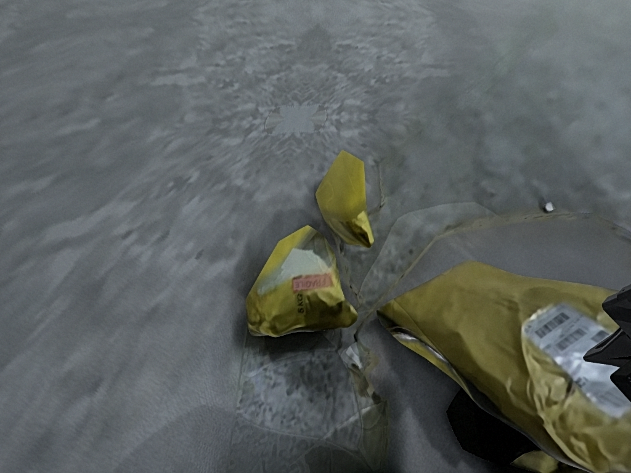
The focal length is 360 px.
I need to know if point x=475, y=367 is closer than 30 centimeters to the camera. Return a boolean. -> False
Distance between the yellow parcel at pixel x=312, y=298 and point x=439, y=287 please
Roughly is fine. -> Approximately 23 centimeters
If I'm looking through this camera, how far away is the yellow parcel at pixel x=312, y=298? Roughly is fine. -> Approximately 63 centimeters
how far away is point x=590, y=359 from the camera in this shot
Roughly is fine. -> Approximately 36 centimeters
